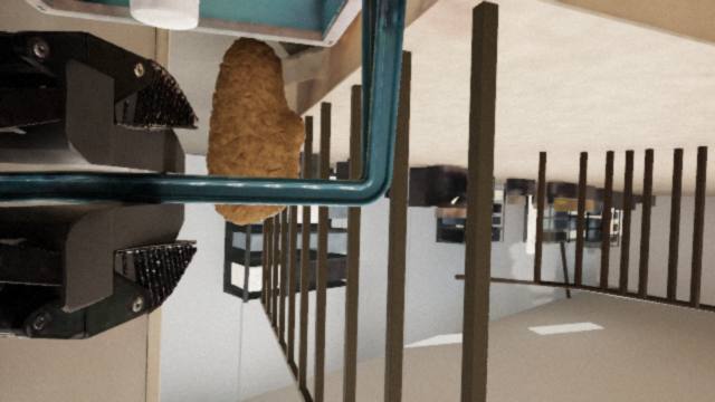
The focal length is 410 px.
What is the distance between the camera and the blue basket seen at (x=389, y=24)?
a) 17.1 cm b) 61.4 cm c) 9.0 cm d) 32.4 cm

a

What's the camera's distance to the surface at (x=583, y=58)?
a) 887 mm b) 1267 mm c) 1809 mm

a

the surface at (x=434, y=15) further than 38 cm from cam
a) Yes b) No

a

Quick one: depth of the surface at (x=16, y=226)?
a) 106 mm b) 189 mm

a

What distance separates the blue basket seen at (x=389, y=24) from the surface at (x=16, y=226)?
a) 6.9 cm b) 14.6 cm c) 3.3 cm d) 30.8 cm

b

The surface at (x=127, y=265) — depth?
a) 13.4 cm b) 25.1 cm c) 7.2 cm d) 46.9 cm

a

